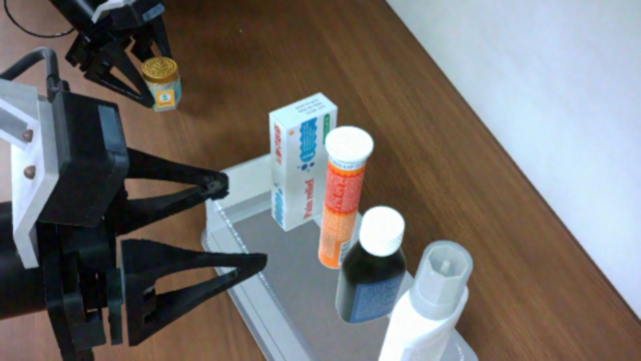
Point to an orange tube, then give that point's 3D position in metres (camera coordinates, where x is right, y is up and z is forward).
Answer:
(339, 204), at (0.014, -0.018, 0.442)

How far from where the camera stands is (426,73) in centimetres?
88.3

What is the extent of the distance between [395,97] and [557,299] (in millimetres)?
361

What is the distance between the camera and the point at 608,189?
2.007 feet

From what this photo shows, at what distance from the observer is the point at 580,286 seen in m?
0.629

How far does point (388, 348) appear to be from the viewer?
15.10 inches

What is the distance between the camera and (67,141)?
0.216 m

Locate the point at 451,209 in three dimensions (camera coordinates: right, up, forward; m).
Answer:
(0.157, -0.034, 0.695)

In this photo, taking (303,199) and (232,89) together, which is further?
(232,89)

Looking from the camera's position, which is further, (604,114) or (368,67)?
(368,67)

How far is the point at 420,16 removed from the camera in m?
0.923

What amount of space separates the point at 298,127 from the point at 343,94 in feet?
1.296

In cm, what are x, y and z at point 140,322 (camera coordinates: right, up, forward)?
(-9.0, -7.1, 28.9)

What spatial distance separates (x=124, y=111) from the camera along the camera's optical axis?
779 mm

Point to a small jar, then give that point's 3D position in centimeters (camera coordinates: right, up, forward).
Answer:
[166, 99], at (-17.7, 9.3, 66.5)

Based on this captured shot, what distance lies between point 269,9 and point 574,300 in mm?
660

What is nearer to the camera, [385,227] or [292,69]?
[385,227]

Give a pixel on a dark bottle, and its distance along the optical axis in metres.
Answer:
(366, 297), 0.435 metres

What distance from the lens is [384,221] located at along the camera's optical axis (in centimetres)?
39.9

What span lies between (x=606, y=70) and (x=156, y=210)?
18.62 inches
